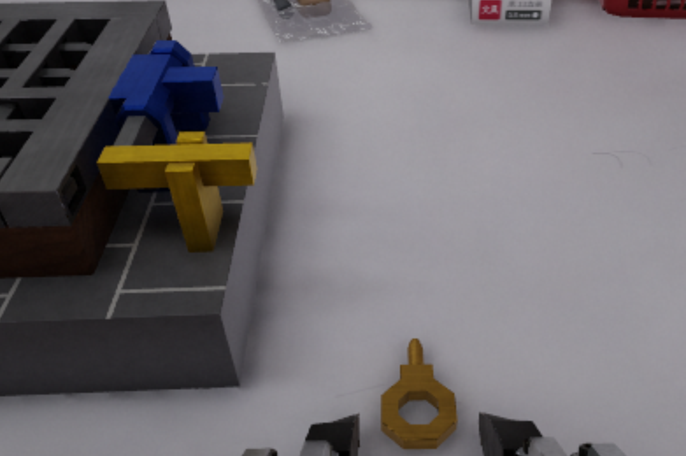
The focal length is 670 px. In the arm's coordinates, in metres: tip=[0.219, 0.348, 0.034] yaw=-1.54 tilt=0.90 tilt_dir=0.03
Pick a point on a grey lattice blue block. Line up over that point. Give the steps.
Grey lattice blue block: at (58, 116)
Where the gripper would land: (417, 425)
Offset right in the picture ≈ -0.126 m
Offset up in the picture ≈ 0.081 m
Picture right, in the arm's axes = (cos(yaw), sin(yaw)) = (cos(-1.54), sin(-1.54)) = (0.031, -1.000)
Picture up, in the arm's axes = (-sin(yaw), cos(yaw)) = (1.000, 0.031)
Move = offset right × picture right + offset up × picture up = -0.126 × (0.031, -1.000) + 0.081 × (1.000, 0.031) = (0.077, 0.129) m
Target = tip + move = (0.219, 0.348) + (0.077, 0.129) = (0.296, 0.477) m
Distance to move = √(0.077² + 0.129²) = 0.150 m
Already lined up (within 0.02 m)? 0.150 ≥ 0.02, so no
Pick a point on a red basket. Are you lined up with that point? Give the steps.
Red basket: at (613, 2)
Where the gripper would land: (417, 425)
Offset right in the picture ≈ 0.156 m
Offset up in the picture ≈ 0.348 m
Picture right, in the arm's axes = (cos(yaw), sin(yaw)) = (cos(-1.54), sin(-1.54)) = (0.031, -1.000)
Picture up, in the arm's axes = (-sin(yaw), cos(yaw)) = (1.000, 0.031)
Move = offset right × picture right + offset up × picture up = 0.156 × (0.031, -1.000) + 0.348 × (1.000, 0.031) = (0.353, -0.145) m
Target = tip + move = (0.219, 0.348) + (0.353, -0.145) = (0.572, 0.203) m
Distance to move = √(0.353² + (-0.145)²) = 0.382 m
Lined up (within 0.02 m)? 0.382 ≥ 0.02, so no
